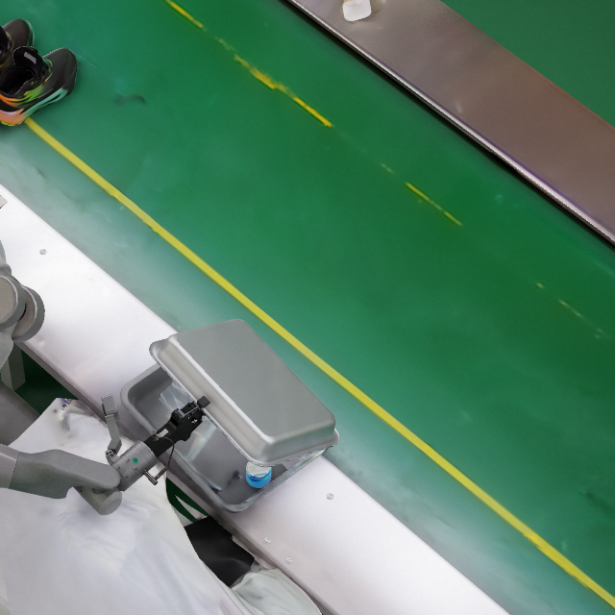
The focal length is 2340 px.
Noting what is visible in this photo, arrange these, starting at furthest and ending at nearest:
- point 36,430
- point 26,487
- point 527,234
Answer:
point 527,234
point 36,430
point 26,487

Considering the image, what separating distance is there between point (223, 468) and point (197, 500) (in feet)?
0.265

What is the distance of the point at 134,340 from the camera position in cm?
477.4

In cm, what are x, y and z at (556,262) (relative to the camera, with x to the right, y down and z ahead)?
(52.5, -9.4, 494.1)

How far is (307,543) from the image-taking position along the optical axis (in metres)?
4.525

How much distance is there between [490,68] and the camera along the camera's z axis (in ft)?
17.079

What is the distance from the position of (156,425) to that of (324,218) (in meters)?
0.633

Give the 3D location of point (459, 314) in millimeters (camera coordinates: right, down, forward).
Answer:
(316, 15, 4861)

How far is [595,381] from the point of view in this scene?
4.776m

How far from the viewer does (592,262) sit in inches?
194.60

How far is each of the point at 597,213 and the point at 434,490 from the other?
762 mm

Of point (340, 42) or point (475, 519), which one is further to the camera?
point (340, 42)

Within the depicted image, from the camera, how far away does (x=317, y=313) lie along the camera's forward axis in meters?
4.855

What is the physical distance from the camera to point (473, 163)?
5083 millimetres

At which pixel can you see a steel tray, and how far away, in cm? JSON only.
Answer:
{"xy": [232, 384], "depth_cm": 451.5}

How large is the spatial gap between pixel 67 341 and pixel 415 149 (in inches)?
35.28

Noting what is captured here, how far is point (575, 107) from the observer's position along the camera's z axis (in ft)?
16.888

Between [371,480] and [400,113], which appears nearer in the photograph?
[371,480]
